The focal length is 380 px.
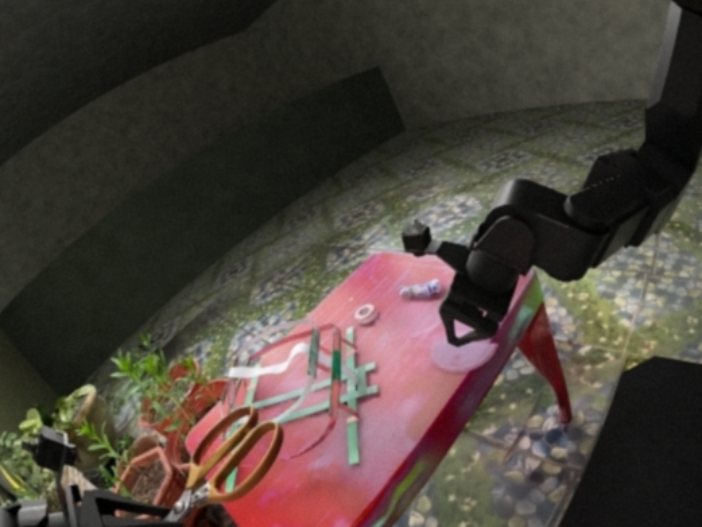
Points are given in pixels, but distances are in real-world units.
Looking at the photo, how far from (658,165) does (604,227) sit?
23.4 centimetres

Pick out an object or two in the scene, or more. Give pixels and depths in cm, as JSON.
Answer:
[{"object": "translucent protractor", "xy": [480, 351], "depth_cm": 50.2}, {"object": "terracotta round pot", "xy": [198, 407], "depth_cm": 120.1}]

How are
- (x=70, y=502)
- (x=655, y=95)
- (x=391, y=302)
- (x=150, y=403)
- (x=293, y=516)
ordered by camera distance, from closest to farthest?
(x=70, y=502)
(x=655, y=95)
(x=293, y=516)
(x=391, y=302)
(x=150, y=403)

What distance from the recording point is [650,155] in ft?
1.276

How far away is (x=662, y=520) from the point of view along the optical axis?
32.7cm

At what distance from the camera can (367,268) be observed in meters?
0.874

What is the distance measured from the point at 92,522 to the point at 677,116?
0.681 meters

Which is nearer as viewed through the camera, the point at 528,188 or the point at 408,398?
the point at 528,188

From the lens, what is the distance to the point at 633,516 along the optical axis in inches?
14.22

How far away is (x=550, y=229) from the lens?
296mm

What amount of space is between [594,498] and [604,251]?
42.3 centimetres

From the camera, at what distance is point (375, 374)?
1.862ft

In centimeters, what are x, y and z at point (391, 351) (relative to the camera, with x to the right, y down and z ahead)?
(6.4, 14.1, 59.6)

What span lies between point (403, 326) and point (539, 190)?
0.370m

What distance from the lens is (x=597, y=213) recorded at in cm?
28.1

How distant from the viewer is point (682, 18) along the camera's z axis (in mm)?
209

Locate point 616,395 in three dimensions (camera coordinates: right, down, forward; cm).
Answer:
(49.4, 24.4, 55.4)

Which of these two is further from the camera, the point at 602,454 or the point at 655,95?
the point at 602,454
